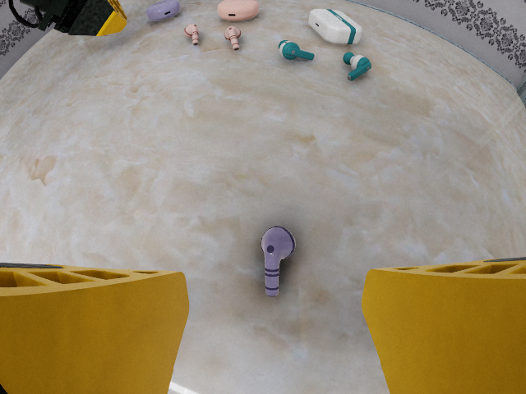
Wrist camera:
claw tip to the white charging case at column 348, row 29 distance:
24.7 cm.
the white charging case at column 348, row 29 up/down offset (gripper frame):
Up: 18.0 cm.
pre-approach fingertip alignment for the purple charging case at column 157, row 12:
Left: 14.4 cm and up: 24.6 cm.
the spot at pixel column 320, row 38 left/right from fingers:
Right: 5.7 cm.
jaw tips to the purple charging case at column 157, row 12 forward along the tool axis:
19.4 cm.
